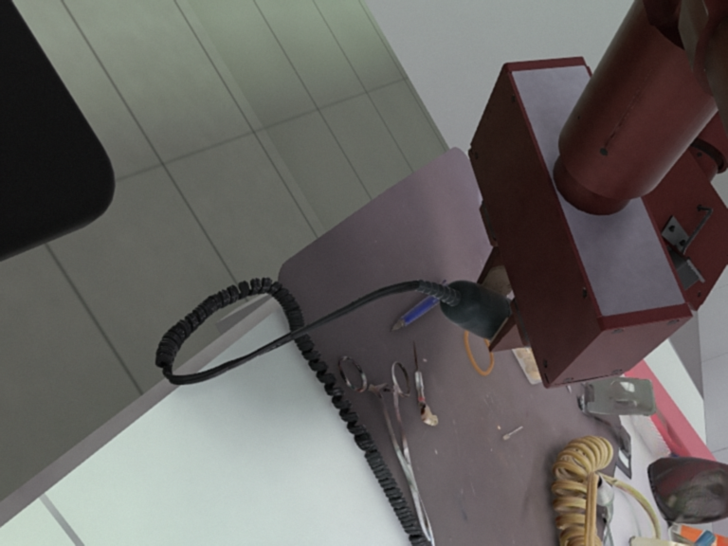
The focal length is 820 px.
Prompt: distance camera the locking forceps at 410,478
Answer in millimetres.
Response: 554 mm.

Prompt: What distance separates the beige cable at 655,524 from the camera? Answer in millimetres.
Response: 877 mm.

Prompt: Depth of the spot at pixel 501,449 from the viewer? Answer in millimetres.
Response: 693 mm.

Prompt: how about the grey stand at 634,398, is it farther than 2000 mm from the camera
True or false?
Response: False.

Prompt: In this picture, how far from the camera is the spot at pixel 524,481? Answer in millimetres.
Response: 701 mm.

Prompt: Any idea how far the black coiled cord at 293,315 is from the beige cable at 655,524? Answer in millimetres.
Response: 560 mm.

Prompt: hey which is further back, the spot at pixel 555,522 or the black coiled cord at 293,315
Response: The spot at pixel 555,522.

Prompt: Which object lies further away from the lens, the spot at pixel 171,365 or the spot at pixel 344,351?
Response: The spot at pixel 344,351.

